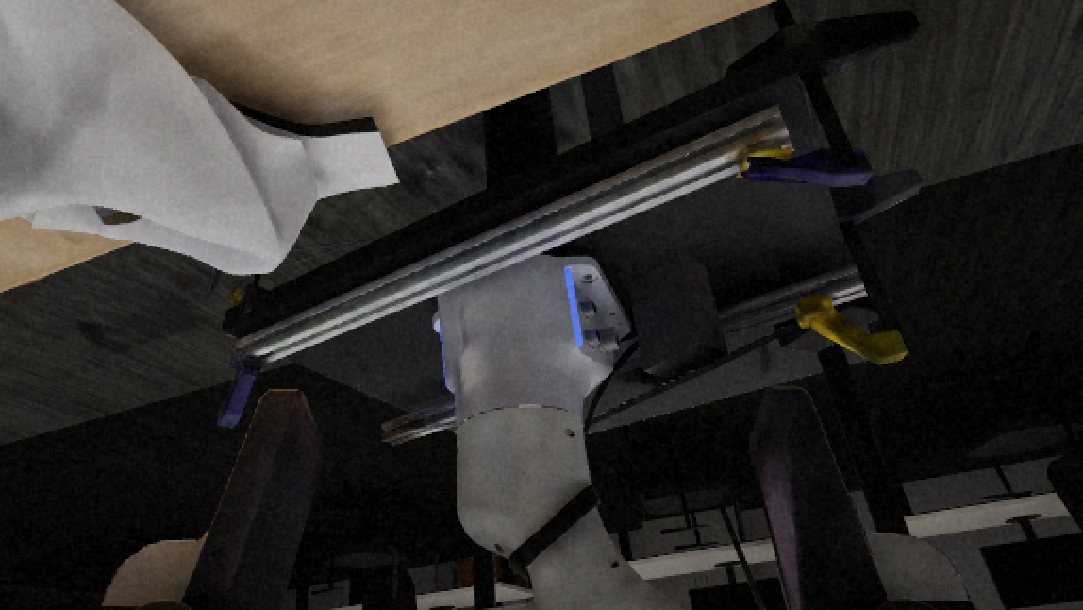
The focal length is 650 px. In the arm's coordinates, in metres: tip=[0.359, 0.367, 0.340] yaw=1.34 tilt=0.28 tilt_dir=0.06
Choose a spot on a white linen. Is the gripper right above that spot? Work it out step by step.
White linen: pixel (53, 121)
Where the gripper would land: above the picture
Gap right in the picture ~ -0.265 m
Gap up in the picture ~ -0.151 m
Picture right, in the arm's axes = (cos(yaw), sin(yaw)) = (cos(1.34), sin(1.34)) = (0.229, 0.973)
Picture up, in the arm's axes = (-sin(yaw), cos(yaw)) = (-0.973, 0.229)
Move = gap right * picture right + gap up * picture up = -0.265 * (0.229, 0.973) + (-0.151) * (-0.973, 0.229) = (0.086, -0.292) m
Target = tip + move = (0.359, 0.367) + (0.086, -0.292) = (0.445, 0.075) m
Length of the move = sqrt(0.086**2 + (-0.292)**2) = 0.304 m
Lined up (within 0.02 m)? 0.304 >= 0.02, so no
